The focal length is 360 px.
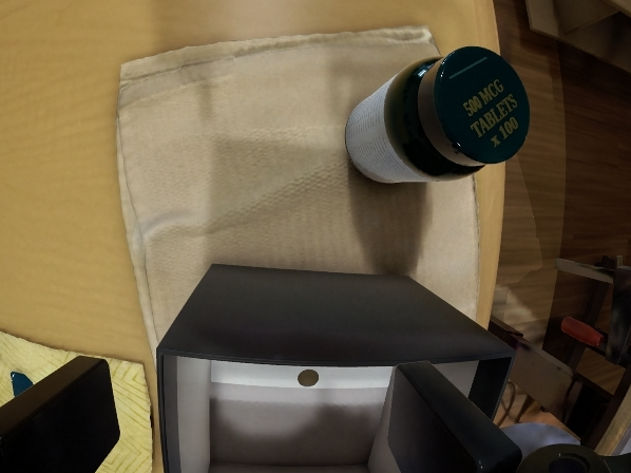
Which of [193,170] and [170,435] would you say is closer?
[170,435]

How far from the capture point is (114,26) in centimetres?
17.4

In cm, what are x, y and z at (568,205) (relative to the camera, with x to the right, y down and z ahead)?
(96.5, -9.9, 111.8)

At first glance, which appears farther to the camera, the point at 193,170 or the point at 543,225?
the point at 543,225

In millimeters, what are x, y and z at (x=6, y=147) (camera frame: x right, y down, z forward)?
(-212, -59, 173)

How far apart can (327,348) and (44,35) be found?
26.2 centimetres

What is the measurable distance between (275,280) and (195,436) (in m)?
0.094

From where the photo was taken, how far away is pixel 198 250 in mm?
196

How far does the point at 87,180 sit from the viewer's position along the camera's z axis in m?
0.187

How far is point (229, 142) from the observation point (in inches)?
7.46

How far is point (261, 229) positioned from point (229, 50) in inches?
4.23

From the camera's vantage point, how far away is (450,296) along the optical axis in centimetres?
22.3

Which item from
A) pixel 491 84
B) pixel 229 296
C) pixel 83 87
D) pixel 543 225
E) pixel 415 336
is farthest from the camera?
pixel 543 225

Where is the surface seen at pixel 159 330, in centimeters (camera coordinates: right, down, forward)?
(-9.4, 6.0, 20.0)

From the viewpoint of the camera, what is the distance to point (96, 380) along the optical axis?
5.8 cm

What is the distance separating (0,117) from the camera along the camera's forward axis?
16.9cm

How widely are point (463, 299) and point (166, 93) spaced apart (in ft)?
0.745

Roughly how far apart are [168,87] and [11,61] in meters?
0.138

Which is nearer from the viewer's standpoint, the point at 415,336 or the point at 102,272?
the point at 415,336

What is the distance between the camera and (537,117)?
1.051 metres

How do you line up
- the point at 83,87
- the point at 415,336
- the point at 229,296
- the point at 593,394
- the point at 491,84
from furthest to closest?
the point at 593,394, the point at 83,87, the point at 229,296, the point at 415,336, the point at 491,84

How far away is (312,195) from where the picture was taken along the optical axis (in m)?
0.200

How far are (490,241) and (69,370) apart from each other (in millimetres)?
244
